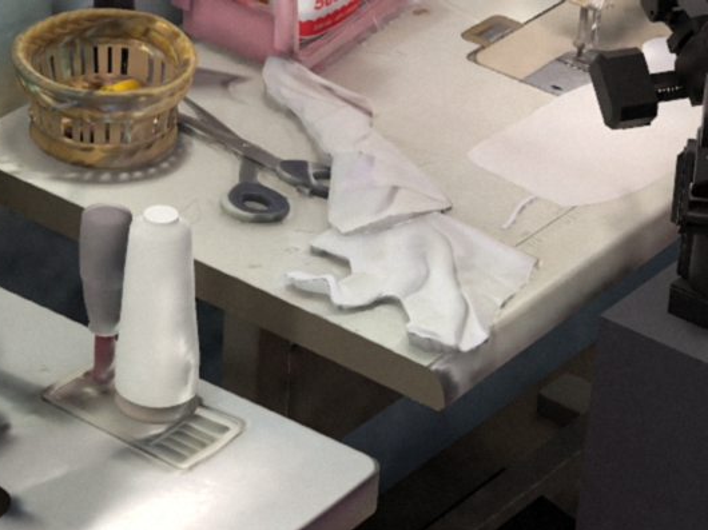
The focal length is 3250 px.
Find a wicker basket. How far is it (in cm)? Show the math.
Pixel: (142, 112)
Opposite edges: (20, 88), (189, 88)
Apparent size = 189 - 20 = 169 px
Real size ≈ 14.2 cm
Distance from the camera = focal length * real size / apparent size = 3250 * 14.2 / 169 = 273.1 cm
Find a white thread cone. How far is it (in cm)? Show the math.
Pixel: (147, 333)
Opposite edges: (120, 315), (196, 315)
Apparent size = 196 - 120 = 76 px
Real size ≈ 5.8 cm
Distance from the camera = focal length * real size / apparent size = 3250 * 5.8 / 76 = 248.0 cm
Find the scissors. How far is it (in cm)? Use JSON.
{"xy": [302, 168], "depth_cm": 275.2}
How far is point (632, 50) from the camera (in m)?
2.65
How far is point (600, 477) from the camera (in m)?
2.67
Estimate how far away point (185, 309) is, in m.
2.44
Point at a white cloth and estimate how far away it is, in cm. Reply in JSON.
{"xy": [369, 172], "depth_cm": 271.8}
